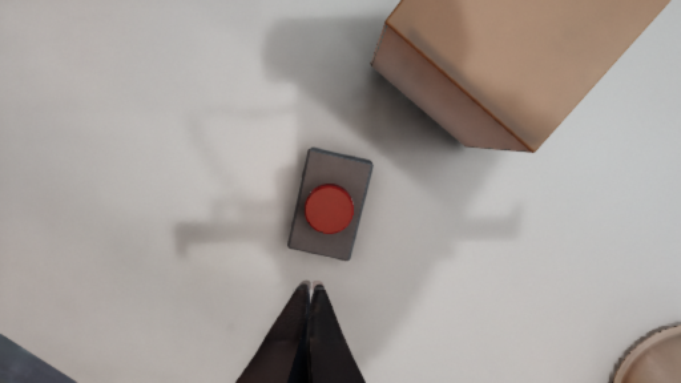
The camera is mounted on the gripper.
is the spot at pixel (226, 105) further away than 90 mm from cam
yes
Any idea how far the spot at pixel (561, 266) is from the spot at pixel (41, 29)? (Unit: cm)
around 29.8 cm
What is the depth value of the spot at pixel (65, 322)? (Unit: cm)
around 19.6 cm
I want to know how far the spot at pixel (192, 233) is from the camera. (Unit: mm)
around 187 mm
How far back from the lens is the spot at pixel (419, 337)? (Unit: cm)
around 19.7 cm
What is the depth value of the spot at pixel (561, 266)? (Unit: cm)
around 19.0 cm
